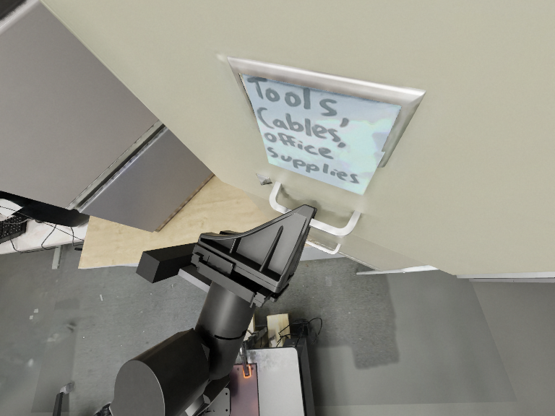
Checking: how far is point (x=399, y=339) from my camera right now, in mm? Answer: About 1323 millimetres.
Of point (x=384, y=369) and point (x=35, y=69), which sits deeper in the scene? Answer: Point (x=384, y=369).
What depth does the camera see point (x=295, y=79) at, in mm? Answer: About 91 millimetres.
distance camera point (x=515, y=415)
Use mm. Answer: About 1125 millimetres.
Which is farther out, point (x=402, y=270) or point (x=415, y=158)? Answer: Point (x=402, y=270).
Could you tell me how far apart point (x=515, y=415) and point (x=295, y=79) really are, in mm? Answer: About 1992 millimetres.
If you stretched a string from point (x=384, y=369) straight to point (x=402, y=270), how long would it be, in mm? Answer: About 1044 millimetres.
